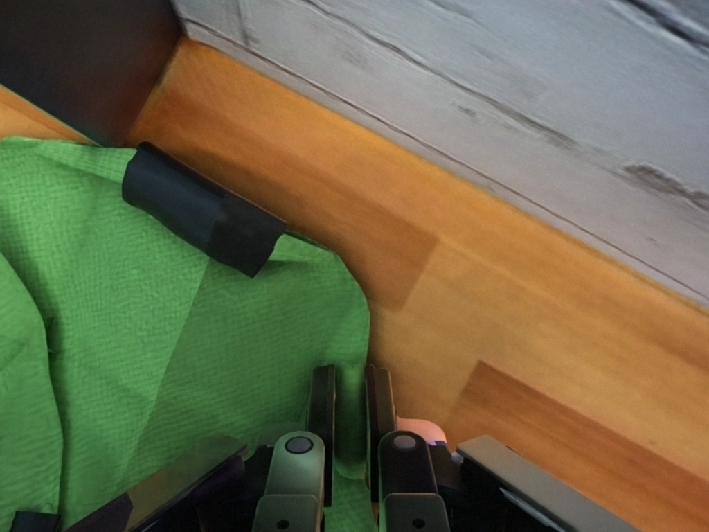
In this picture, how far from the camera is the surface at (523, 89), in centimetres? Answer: Approximately 11.4 cm.
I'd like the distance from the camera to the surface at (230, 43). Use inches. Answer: 7.0 in or so.
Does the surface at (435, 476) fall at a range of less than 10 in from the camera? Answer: Yes.
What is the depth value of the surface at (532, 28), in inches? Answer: 3.6 in, roughly.
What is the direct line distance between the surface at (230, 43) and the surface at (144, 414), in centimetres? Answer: They're about 11.4 cm apart.
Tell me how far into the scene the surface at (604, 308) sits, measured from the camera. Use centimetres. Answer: Roughly 19.5 cm from the viewpoint.
